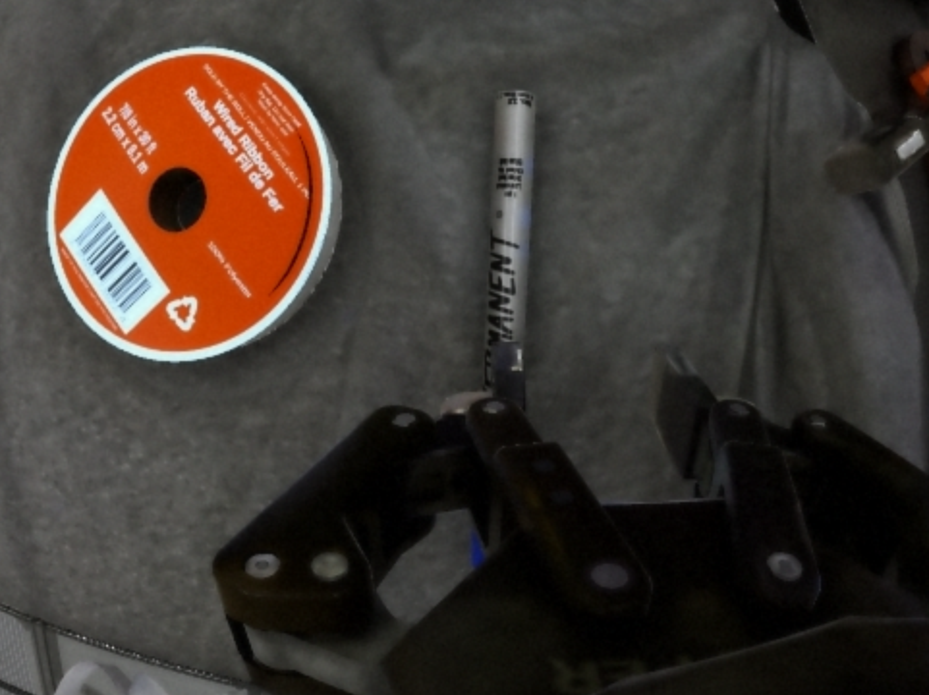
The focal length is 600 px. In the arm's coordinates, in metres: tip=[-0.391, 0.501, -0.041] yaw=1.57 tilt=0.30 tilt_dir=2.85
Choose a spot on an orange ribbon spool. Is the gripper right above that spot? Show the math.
Orange ribbon spool: pixel (112, 188)
Spot straight below the gripper: (562, 362)
Offset right in the image ≈ -0.150 m
Offset up in the image ≈ 0.055 m
Image right, in the arm's axes = (cos(yaw), sin(yaw)) = (cos(1.57), sin(1.57)) = (0.001, 1.000)
Image up, in the arm's axes = (-sin(yaw), cos(yaw)) = (-1.000, 0.001)
Move = offset right × image right + offset up × image up = -0.150 × (0.001, 1.000) + 0.055 × (-1.000, 0.001) = (-0.055, -0.150) m
New position = tip + move = (-0.391, 0.501) + (-0.055, -0.150) = (-0.446, 0.351) m
Distance to move = √((-0.055)² + (-0.150)²) = 0.160 m
Lined up (within 0.02 m)? 0.160 ≥ 0.02, so no
